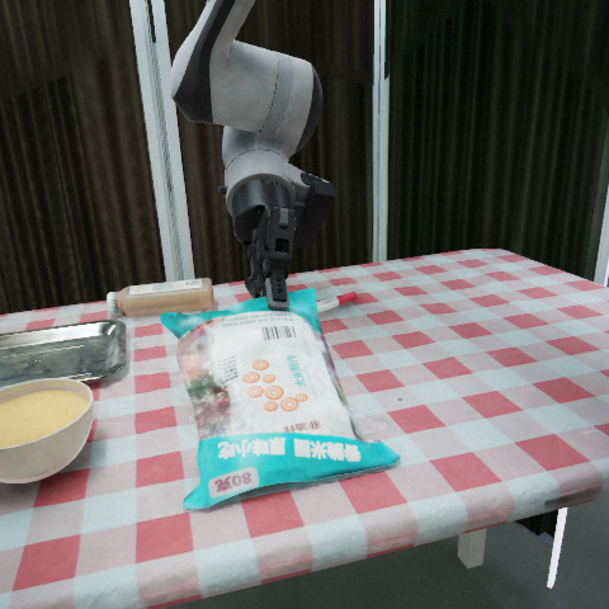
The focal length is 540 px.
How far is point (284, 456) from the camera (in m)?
0.430
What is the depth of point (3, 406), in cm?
50.0
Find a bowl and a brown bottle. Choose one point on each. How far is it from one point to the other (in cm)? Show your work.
Bowl: pixel (51, 452), depth ≈ 43.6 cm
Brown bottle: pixel (140, 297), depth ≈ 79.9 cm
Gap across the image ≈ 13.1 cm
Depth gap = 79.9 − 43.6 = 36.3 cm
Distance = √(gap across the image² + depth gap²) = √(13.1² + 36.3²) = 38.6 cm
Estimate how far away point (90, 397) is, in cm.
48.2
